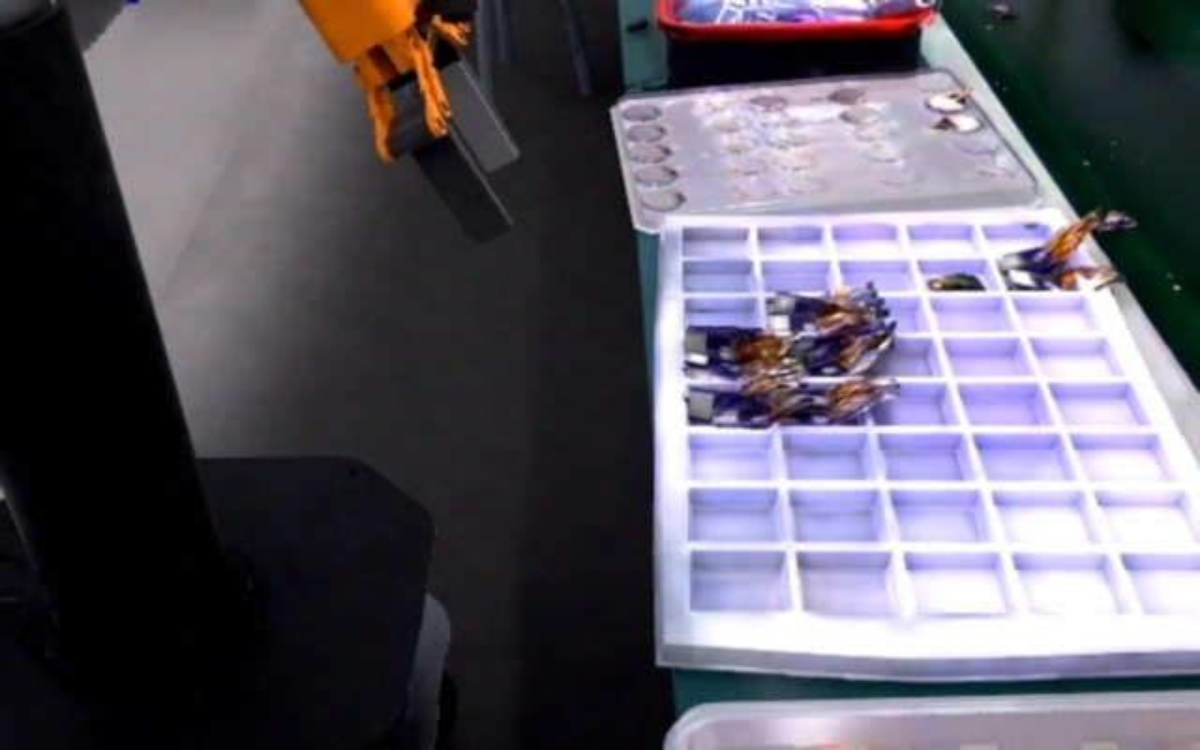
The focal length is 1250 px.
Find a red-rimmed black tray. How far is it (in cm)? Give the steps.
Location: (698, 57)
Opposite edges: (666, 45), (920, 45)
Apparent span = 920 - 666 = 254 px
Actual span ≈ 25.1 cm
Depth = focal length × actual span / apparent span = 1250 × 25.1 / 254 = 123.5 cm
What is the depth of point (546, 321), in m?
2.319
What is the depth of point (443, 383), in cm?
217.0
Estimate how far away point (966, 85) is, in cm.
127.9
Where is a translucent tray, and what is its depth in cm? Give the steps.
Location: (672, 147)
Opposite edges: (620, 160), (1002, 135)
Apparent span = √((1002 - 620)² + (160 - 135)²) = 383 px
Actual span ≈ 34.6 cm
Depth = focal length × actual span / apparent span = 1250 × 34.6 / 383 = 112.9 cm
